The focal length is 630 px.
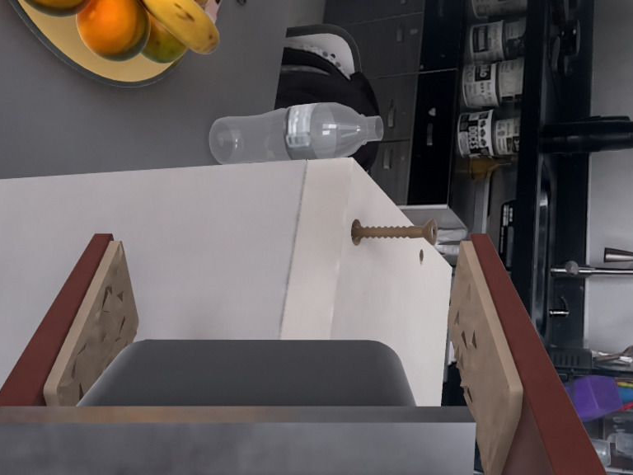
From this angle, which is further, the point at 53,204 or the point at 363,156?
the point at 363,156

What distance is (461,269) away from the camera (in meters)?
0.121

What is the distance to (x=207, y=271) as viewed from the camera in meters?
0.187

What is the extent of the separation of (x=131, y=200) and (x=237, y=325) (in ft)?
0.208

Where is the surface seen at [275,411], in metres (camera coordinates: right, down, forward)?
(-0.002, 0.010, 0.036)

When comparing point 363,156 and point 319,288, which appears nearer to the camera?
point 319,288

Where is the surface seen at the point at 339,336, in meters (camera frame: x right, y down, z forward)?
(0.006, 0.026, 0.169)

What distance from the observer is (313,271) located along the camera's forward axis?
0.172 meters

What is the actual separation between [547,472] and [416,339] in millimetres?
145

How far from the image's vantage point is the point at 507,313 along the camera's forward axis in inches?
4.17

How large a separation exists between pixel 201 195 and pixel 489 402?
0.397 ft

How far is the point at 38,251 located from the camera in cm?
22.2

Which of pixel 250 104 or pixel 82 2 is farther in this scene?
pixel 250 104

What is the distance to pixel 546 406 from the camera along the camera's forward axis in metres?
0.090

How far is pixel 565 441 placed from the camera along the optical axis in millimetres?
85

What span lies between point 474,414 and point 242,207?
0.100 meters

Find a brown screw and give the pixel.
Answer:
[426, 230]

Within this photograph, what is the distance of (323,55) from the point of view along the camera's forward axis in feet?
3.448
